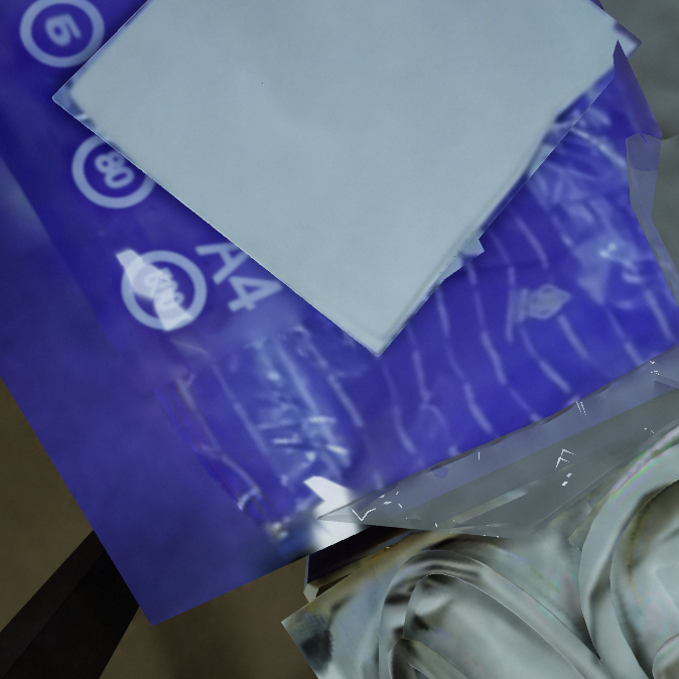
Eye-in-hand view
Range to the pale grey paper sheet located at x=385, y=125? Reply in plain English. The pale grey paper sheet located at x=385, y=125 is at a depth of 583 mm.
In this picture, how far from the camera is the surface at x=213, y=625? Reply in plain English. The distance from the camera to the surface at x=213, y=625 is 1020 mm.
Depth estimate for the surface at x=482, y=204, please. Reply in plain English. Measured from the camera, the surface at x=482, y=204 is 585 mm away.
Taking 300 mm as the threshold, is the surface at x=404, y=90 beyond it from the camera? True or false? true
